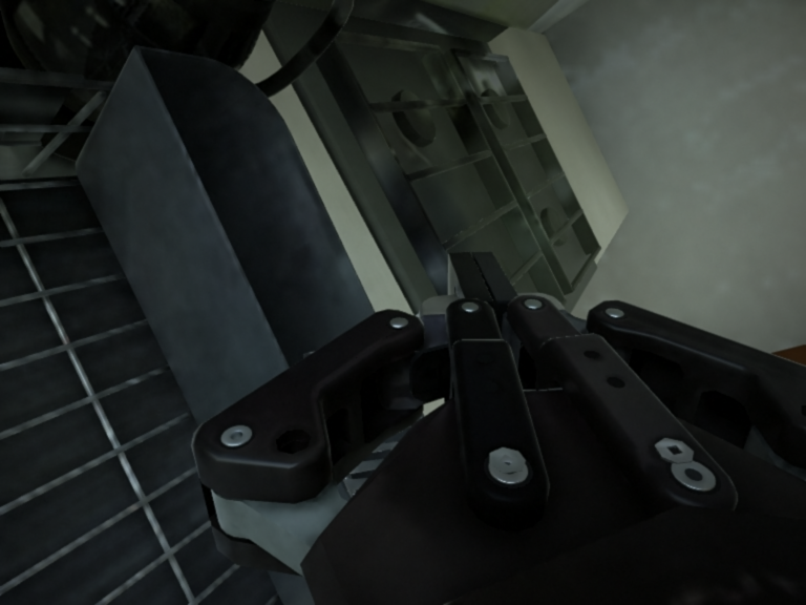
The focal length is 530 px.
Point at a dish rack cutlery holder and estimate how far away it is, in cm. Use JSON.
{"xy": [242, 186], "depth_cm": 33.7}
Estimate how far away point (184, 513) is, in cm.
31.9
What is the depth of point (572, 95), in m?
1.773
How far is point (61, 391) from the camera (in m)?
0.292
